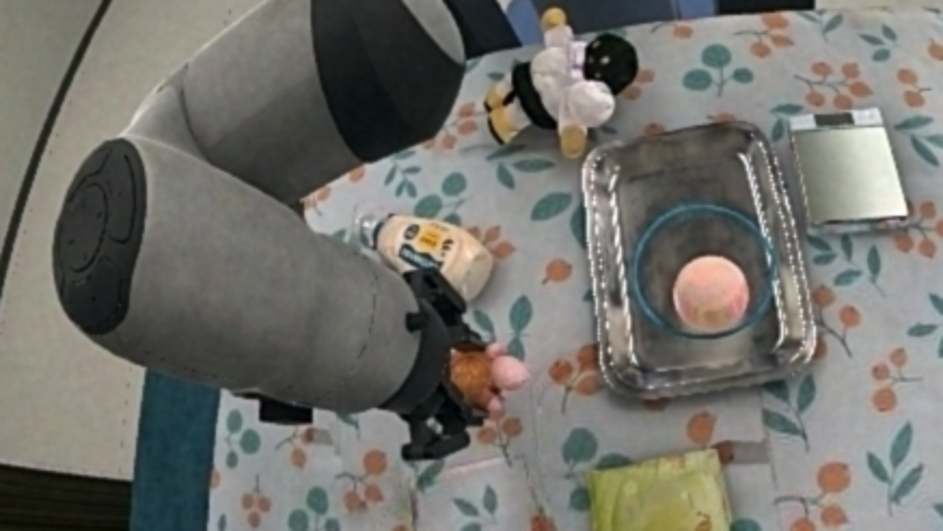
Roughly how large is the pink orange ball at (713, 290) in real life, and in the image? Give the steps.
Actual size ≈ 6.2 cm
Endpoints: (684, 321), (737, 267)
Size in the image = √((737 - 684)² + (321 - 267)²) = 76 px
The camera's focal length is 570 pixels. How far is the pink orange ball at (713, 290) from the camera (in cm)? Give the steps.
Distance = focal length · actual size / size in the image = 570 · 6.2 / 76 = 46.5 cm
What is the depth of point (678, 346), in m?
0.488
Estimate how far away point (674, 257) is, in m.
0.509
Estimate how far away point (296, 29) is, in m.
0.194
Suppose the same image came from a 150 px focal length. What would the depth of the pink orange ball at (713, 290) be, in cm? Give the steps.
Distance = focal length · actual size / size in the image = 150 · 6.2 / 76 = 12.2 cm
